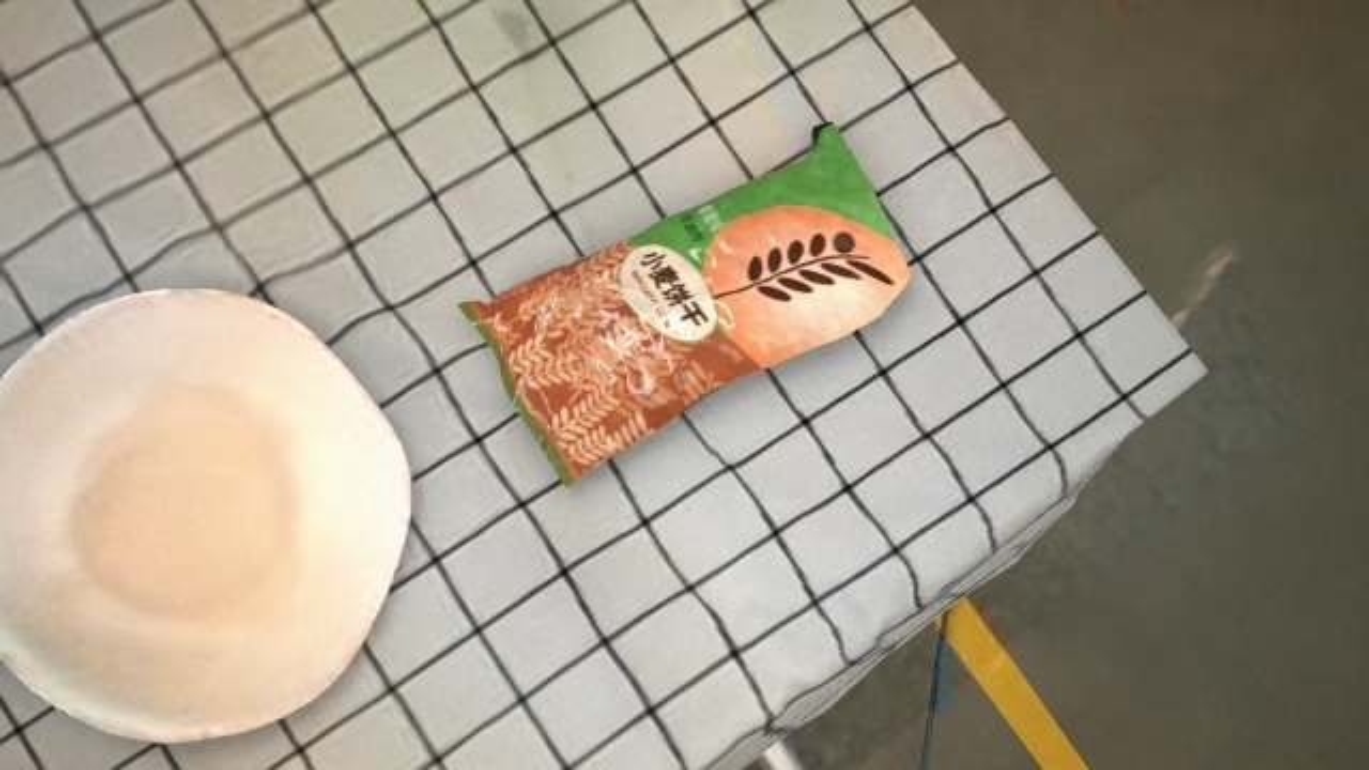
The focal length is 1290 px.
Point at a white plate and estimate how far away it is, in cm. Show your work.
Location: (268, 463)
Opposite edges: (206, 289), (206, 739)
Apparent size = 739 - 289 = 450 px
Actual size ≈ 19.8 cm
Depth = focal length · actual size / apparent size = 1290 · 19.8 / 450 = 56.8 cm
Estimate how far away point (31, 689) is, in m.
0.55
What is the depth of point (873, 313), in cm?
61.7
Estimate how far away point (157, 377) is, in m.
0.59
